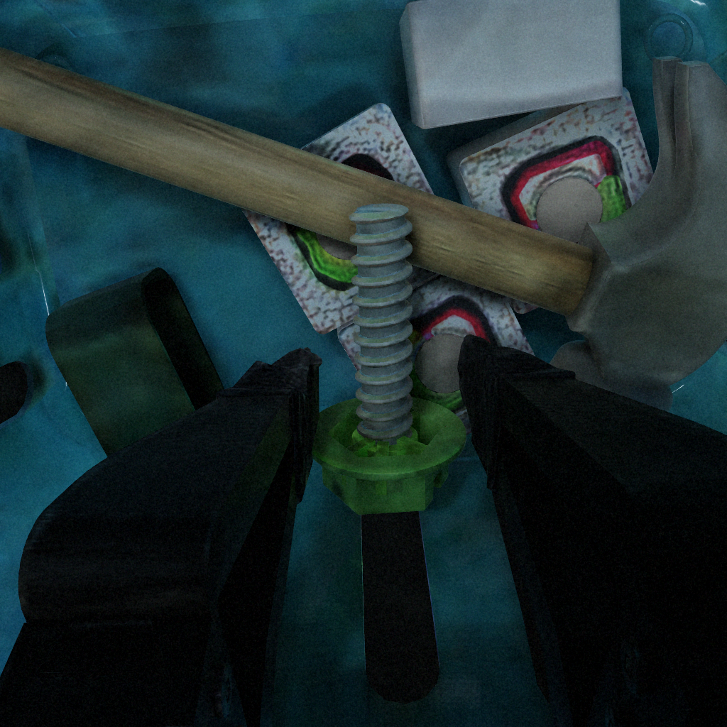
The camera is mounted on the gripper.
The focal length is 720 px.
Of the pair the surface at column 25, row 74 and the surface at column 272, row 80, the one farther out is the surface at column 272, row 80.
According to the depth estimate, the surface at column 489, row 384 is 0.124 m from the camera.
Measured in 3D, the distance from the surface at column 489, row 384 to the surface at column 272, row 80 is 0.090 m.
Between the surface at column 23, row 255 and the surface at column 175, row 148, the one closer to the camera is the surface at column 175, row 148.
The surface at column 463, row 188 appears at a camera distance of 0.157 m.
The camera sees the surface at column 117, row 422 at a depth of 0.162 m.
